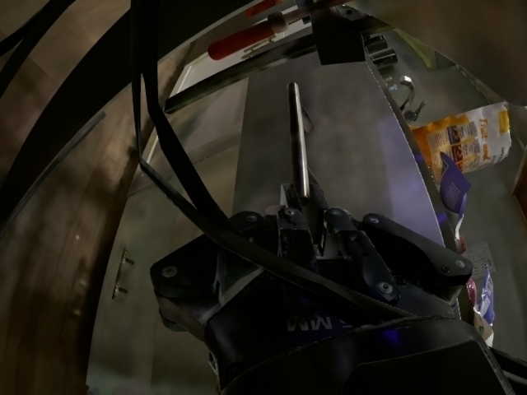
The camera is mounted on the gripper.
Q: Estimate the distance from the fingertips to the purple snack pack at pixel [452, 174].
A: 24.0 centimeters.
